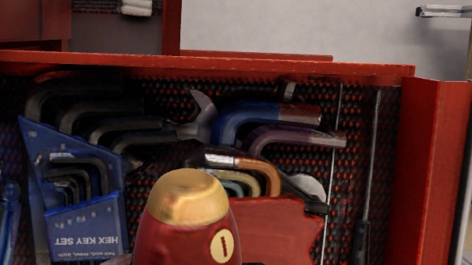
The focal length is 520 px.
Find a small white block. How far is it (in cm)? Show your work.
Position in the image: (145, 8)
Opposite edges: (123, 4), (152, 8)
Span in the image = sqrt((152 - 123)**2 + (8 - 4)**2) = 29 px
True span ~ 1.9 cm
Depth = focal length * true span / span in the image = 520 * 1.9 / 29 = 34.1 cm
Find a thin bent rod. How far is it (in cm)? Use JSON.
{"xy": [313, 77], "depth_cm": 23.4}
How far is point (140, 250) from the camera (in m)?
0.15
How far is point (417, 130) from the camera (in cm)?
22.2
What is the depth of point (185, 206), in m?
0.14
